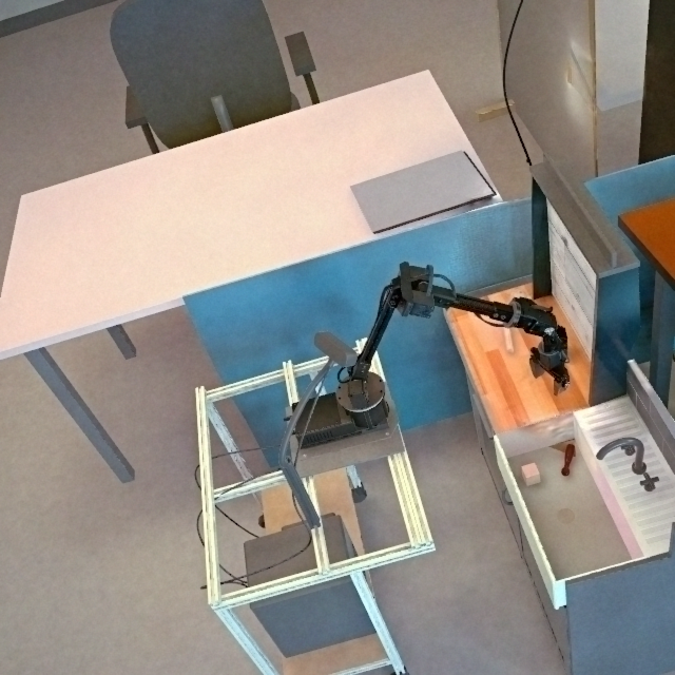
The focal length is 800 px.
**Question:** is point (562, 214) nearer to camera compared to the laptop at pixel (424, 181)
(Y/N)
**Answer:** Y

**Question:** Would you say point (459, 196) or point (72, 492) is farther from the camera?
**Answer:** Point (72, 492)

**Question:** Where along the depth axis is point (659, 655), counting from the camera?
**Answer:** Around 1.68 m

**Question:** At what distance from the camera does point (363, 498) appear?
**Answer:** Around 2.22 m

